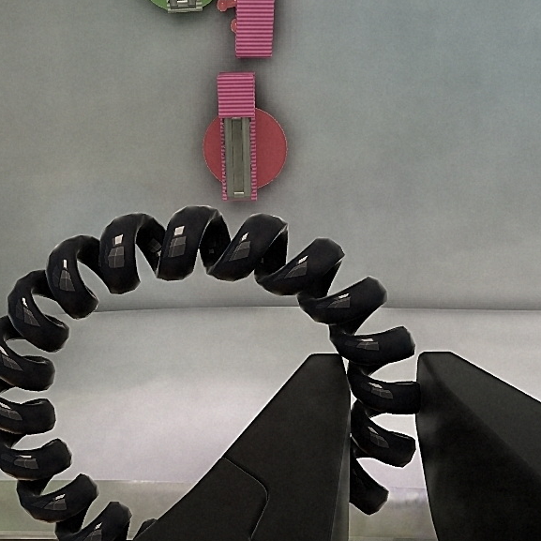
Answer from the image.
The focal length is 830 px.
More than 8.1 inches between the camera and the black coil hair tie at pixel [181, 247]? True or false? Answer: False
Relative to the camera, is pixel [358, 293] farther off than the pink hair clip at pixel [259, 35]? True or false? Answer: False
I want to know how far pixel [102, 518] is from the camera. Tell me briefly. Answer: The distance from the camera to pixel [102, 518] is 4.2 inches.
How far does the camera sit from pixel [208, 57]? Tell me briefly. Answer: Seen from the camera, pixel [208, 57] lies at a depth of 9.2 inches.
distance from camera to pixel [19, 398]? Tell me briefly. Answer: The range from the camera to pixel [19, 398] is 8.5 inches.
